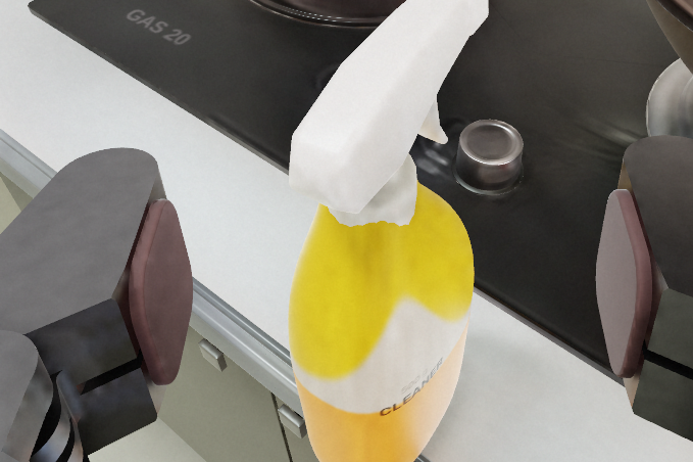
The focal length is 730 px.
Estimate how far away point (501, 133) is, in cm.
47.4
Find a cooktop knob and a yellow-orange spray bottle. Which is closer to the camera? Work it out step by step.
Cooktop knob: at (484, 169), depth ~ 45.9 cm
Yellow-orange spray bottle: at (362, 342), depth ~ 25.4 cm
Depths: 25.4 < 45.9
Answer: yellow-orange spray bottle
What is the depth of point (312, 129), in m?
0.198
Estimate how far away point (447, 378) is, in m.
0.331
